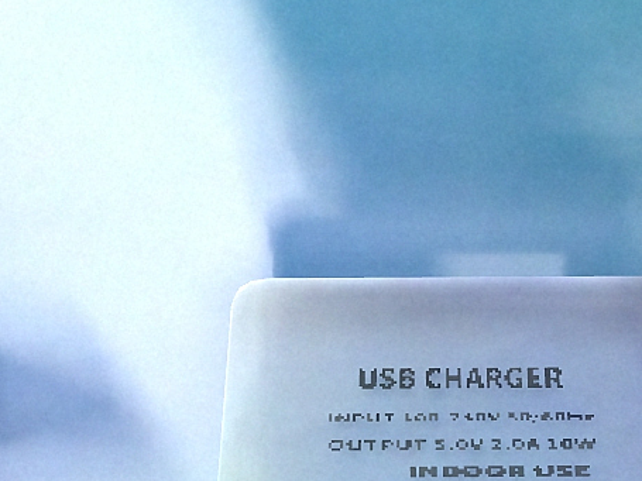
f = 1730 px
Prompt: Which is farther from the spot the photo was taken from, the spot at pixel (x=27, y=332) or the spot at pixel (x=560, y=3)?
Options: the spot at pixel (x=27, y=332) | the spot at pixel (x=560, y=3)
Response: the spot at pixel (x=27, y=332)

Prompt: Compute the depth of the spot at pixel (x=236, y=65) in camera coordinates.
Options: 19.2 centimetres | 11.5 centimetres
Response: 11.5 centimetres

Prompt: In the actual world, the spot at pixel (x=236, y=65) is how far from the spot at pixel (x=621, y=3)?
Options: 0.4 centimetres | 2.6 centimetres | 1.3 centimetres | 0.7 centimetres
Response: 2.6 centimetres

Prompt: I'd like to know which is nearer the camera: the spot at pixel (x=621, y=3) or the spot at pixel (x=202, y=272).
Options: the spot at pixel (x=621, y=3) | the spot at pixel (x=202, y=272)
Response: the spot at pixel (x=621, y=3)

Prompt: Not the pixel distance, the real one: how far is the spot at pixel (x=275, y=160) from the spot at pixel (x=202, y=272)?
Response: 1.6 centimetres.

